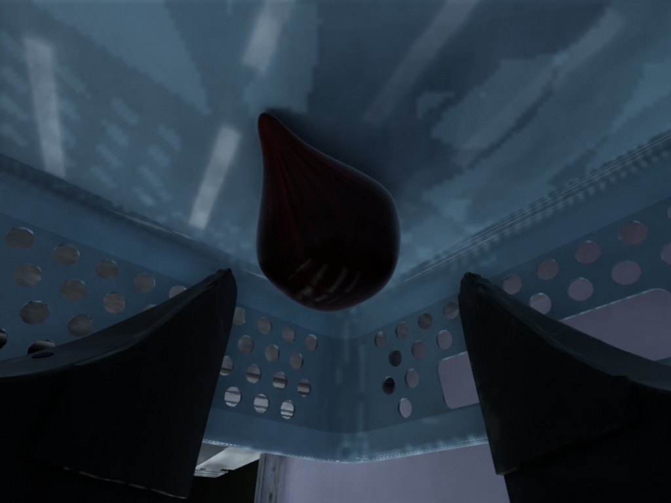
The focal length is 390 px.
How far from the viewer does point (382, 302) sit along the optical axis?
20.6cm

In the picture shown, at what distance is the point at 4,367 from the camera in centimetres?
6.5

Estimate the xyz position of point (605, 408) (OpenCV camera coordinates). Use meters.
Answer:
(0.045, 0.026, 0.065)

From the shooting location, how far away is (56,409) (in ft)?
0.21

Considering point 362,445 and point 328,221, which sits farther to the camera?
point 362,445

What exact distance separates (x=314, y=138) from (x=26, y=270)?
171 millimetres

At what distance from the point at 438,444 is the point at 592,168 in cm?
12.2

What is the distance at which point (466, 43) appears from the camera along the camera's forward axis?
0.10 meters

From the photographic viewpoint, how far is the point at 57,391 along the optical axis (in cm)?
6.5

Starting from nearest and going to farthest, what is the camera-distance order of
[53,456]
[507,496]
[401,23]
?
[53,456] < [401,23] < [507,496]

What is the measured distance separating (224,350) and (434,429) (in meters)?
0.10

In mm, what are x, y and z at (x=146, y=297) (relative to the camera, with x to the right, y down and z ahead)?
(-77, 19, 159)

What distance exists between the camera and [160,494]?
0.333 feet

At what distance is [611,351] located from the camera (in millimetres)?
80

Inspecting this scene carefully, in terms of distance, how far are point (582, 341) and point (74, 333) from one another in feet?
0.93

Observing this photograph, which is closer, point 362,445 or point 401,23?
point 401,23

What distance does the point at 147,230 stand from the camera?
16.6 cm

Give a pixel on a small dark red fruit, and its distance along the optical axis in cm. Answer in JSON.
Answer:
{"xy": [337, 219], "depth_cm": 10.7}
